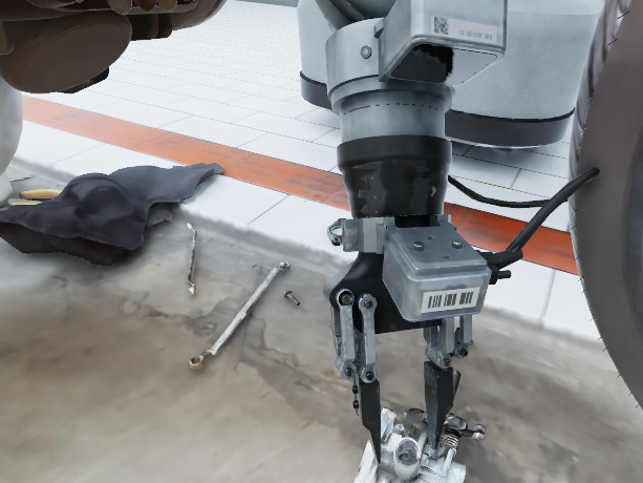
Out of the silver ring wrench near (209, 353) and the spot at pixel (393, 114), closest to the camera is the spot at pixel (393, 114).
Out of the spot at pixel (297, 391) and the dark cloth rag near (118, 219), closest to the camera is the spot at pixel (297, 391).
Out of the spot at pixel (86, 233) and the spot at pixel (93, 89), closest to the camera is the spot at pixel (86, 233).
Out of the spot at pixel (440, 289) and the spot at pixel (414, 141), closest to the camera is the spot at pixel (440, 289).
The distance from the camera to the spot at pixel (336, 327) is 10 in.
